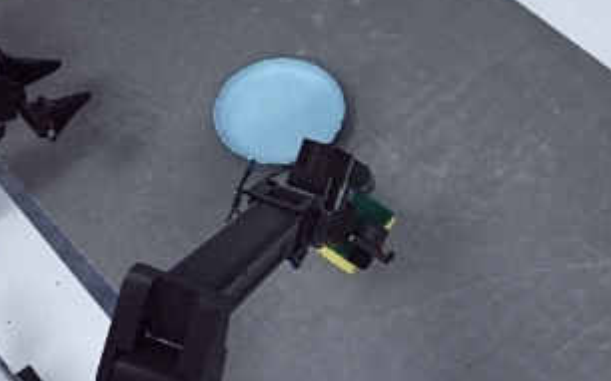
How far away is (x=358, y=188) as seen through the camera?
38.19 inches

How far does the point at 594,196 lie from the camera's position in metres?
1.16

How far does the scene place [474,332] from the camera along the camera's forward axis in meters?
1.07

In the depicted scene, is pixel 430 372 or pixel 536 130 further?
pixel 536 130

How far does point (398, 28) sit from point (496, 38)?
0.16 m

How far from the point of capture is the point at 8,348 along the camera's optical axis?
1.14 m

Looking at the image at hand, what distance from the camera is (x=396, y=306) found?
43.47 inches

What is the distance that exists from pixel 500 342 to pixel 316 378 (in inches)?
9.85

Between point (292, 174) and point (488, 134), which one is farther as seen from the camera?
point (488, 134)

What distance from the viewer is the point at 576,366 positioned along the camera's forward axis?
40.62 inches

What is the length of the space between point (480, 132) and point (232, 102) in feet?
1.27

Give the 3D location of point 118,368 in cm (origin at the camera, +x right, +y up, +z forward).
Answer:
(-14.8, -14.3, 66.6)

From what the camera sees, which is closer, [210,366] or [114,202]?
[210,366]

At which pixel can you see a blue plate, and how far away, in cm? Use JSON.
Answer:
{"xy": [294, 112], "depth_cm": 128.7}

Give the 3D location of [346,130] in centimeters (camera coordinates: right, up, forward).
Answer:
(6.5, 9.2, 126.6)

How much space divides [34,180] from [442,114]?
2.029 feet

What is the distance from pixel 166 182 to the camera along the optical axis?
49.08 inches

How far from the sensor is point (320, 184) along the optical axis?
90.4 centimetres
